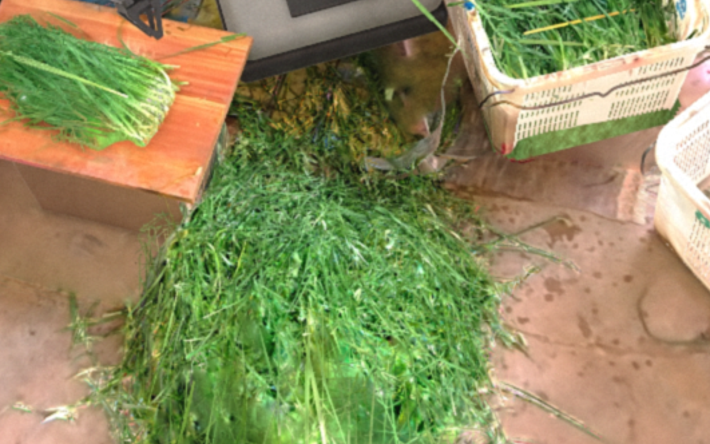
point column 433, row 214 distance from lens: 9 feet
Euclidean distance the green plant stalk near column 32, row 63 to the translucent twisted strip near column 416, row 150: 3 feet
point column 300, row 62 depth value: 10 feet
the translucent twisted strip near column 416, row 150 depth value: 10 feet
